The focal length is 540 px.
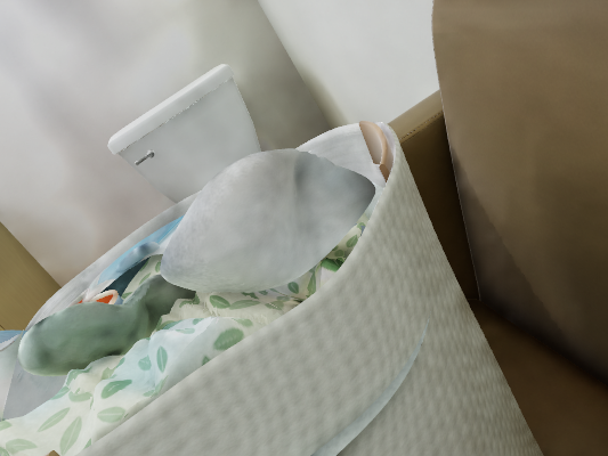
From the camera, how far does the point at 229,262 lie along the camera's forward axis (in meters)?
0.336

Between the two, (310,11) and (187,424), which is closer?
(187,424)

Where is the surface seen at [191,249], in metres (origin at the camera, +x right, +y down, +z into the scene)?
(-0.070, 0.013, 0.334)

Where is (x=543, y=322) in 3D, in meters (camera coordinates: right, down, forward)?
(0.286, 0.112, 0.641)

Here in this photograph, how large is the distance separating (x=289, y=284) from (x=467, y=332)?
0.139m

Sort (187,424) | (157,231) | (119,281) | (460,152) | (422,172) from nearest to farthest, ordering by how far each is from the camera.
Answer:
(187,424) < (119,281) < (157,231) < (460,152) < (422,172)

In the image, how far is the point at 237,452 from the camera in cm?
27.3

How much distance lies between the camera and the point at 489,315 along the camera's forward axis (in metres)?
0.731

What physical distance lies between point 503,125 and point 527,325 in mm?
275

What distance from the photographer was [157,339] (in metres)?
0.297

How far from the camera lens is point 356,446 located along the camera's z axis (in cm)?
30.2

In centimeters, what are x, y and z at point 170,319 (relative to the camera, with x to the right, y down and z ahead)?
(-9.2, 6.3, 37.1)

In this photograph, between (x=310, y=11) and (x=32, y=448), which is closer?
(x=32, y=448)

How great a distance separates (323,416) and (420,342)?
81 millimetres

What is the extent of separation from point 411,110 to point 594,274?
370 mm

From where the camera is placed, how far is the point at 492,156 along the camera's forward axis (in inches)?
23.63

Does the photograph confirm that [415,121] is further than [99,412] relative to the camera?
Yes

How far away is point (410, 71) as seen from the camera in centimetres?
116.1

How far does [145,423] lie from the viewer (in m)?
0.256

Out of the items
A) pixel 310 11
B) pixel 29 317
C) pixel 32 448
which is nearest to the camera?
pixel 32 448

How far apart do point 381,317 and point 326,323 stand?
41 millimetres

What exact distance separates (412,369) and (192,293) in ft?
0.528

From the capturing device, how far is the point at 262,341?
0.889ft
